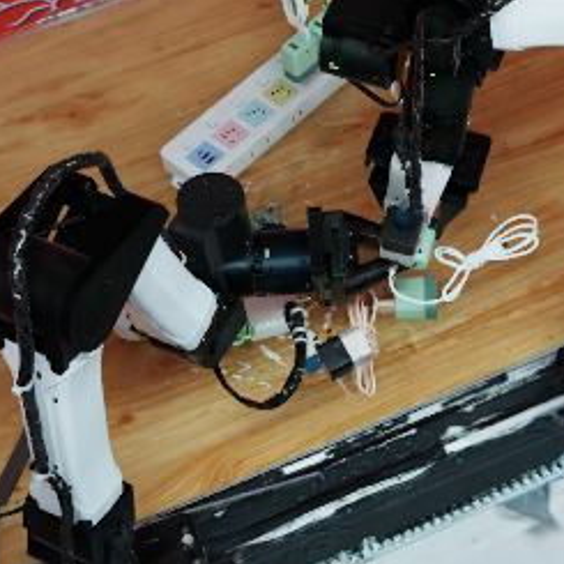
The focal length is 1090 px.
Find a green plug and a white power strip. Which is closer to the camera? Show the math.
Green plug: at (424, 254), depth ~ 100.6 cm
White power strip: at (288, 104), depth ~ 127.8 cm
Depths: 100.6 < 127.8
Closer to the camera: green plug
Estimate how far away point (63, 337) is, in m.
0.726
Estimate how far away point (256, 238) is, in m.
1.002
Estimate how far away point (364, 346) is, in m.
0.990
